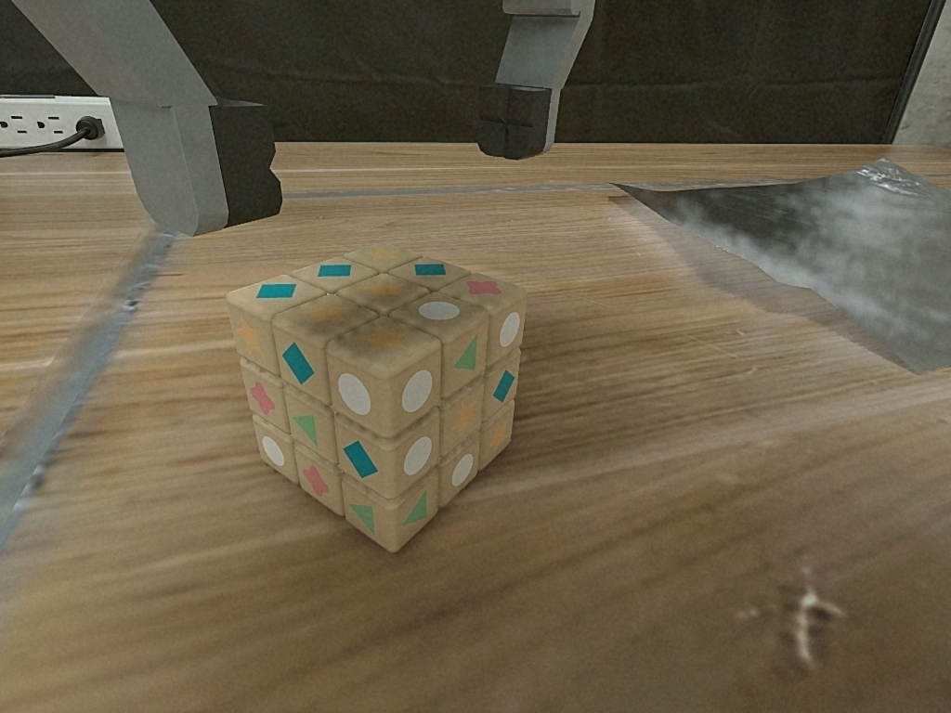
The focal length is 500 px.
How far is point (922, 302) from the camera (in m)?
0.286
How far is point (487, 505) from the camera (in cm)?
14.3
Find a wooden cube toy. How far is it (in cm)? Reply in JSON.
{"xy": [410, 421], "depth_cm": 11.1}
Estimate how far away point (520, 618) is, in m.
0.115
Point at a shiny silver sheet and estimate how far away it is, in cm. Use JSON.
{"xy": [904, 277], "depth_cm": 32.1}
